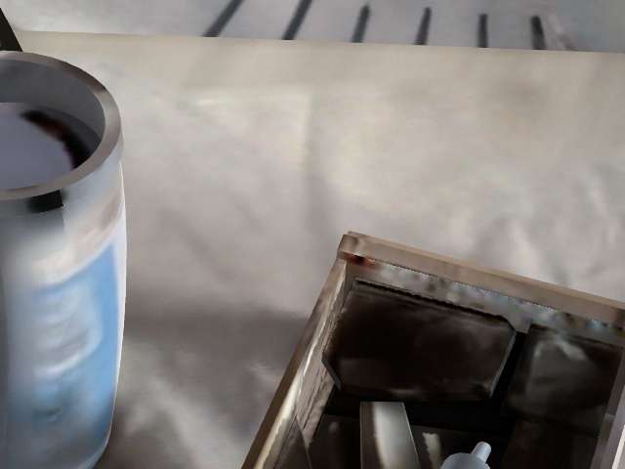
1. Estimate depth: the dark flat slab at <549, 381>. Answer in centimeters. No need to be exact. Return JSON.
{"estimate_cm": 59}
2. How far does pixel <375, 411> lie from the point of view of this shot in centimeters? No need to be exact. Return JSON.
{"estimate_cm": 58}
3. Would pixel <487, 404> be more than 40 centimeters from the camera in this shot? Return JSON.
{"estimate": true}
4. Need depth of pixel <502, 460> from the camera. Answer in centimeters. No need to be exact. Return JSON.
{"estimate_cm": 57}
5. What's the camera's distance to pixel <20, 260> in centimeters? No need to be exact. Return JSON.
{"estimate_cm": 53}
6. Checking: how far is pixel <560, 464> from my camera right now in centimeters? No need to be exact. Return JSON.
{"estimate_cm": 57}
